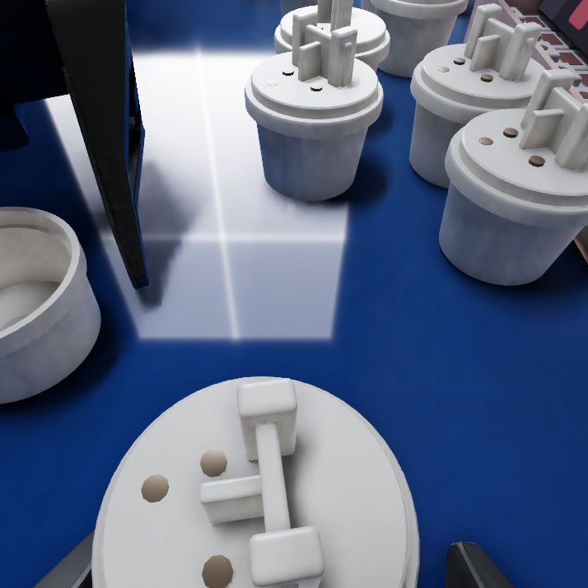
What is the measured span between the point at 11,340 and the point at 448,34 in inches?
9.78

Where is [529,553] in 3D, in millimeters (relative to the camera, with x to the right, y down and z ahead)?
(52, 58, 102)

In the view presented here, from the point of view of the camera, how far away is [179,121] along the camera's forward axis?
21.8 centimetres

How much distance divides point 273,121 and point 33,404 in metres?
0.112

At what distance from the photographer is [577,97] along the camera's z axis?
16.9 cm

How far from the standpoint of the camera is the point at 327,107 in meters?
0.146

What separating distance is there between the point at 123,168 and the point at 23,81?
0.192 feet

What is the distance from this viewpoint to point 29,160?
19.5 centimetres

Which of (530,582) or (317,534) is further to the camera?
(530,582)

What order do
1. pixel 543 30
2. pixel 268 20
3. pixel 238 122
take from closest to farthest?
pixel 238 122 → pixel 543 30 → pixel 268 20

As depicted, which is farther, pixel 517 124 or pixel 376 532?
pixel 517 124

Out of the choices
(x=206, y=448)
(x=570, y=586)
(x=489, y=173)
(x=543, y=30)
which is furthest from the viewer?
(x=543, y=30)

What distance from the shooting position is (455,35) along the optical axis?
29.3 centimetres

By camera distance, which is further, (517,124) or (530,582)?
(517,124)

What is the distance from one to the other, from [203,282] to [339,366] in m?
0.054

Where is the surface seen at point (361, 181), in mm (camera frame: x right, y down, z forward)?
(28, -47, 190)

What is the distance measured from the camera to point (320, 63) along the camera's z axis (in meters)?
0.156

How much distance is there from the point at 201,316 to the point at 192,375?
21 millimetres

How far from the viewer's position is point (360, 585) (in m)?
0.062

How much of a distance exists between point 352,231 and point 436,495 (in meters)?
0.094

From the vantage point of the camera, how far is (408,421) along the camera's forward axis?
0.399ft

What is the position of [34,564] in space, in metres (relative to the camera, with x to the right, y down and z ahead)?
(-0.056, 0.059, 0.098)

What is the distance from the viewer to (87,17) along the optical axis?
12.0cm
